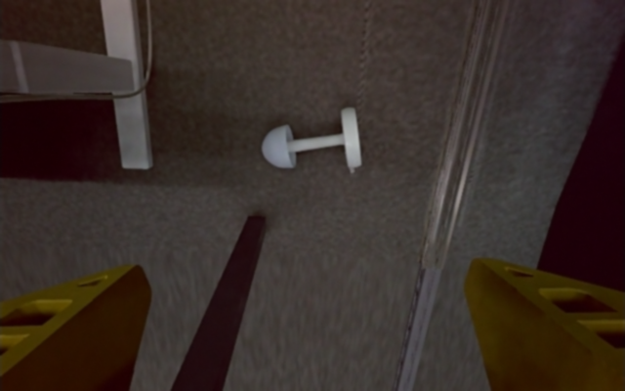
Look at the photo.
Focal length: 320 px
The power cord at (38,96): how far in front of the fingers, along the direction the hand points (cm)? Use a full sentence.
The forward distance from the fingertips along the gripper's pointing direction to the power cord at (38,96) is 29.6 centimetres.
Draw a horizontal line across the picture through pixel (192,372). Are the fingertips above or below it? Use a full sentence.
The fingertips appear above pixel (192,372) in the picture.
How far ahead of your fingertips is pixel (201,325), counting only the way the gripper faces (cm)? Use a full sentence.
Measured along the approach axis, the fingertips are short of pixel (201,325) by 18.2 centimetres.
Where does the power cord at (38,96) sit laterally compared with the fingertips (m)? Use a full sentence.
Relative to the jaws, the side-to-side position of the power cord at (38,96) is 0.300 metres to the left.
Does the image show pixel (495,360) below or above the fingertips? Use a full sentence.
Pixel (495,360) appears below the fingertips in the image.
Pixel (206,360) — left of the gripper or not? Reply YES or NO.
YES
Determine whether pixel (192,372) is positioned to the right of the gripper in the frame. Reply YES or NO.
NO
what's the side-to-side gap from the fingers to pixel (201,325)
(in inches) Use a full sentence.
The lateral shift required before the jaws line up with pixel (201,325) is 5.4 inches to the left.
